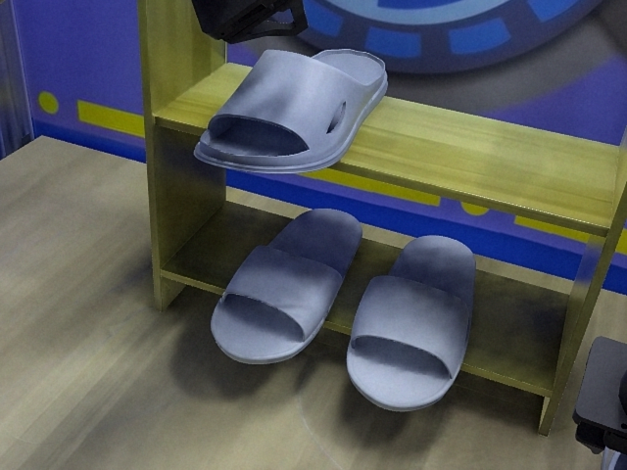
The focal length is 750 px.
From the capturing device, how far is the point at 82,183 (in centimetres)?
102.4

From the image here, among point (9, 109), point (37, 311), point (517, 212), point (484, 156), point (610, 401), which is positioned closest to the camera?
point (610, 401)

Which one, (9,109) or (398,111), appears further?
(9,109)

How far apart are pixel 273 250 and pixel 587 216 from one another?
11.79 inches

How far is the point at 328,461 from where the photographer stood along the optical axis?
26.17 inches

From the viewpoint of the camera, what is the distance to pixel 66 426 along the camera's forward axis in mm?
679

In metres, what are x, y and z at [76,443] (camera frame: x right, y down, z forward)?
(-0.210, 0.185, 0.665)

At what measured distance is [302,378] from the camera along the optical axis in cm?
74.7

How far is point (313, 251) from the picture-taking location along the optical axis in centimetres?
80.6

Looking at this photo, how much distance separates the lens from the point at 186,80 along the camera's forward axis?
2.383 feet

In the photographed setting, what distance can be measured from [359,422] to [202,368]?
16.6 cm

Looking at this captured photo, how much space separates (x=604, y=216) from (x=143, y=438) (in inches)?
17.22

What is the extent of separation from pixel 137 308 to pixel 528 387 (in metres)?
0.415

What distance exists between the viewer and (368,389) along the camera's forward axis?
652 millimetres

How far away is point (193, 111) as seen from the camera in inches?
27.55

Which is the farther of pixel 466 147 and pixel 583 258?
pixel 583 258

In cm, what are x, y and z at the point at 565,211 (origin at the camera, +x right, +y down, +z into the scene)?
(19.9, -1.9, 59.1)
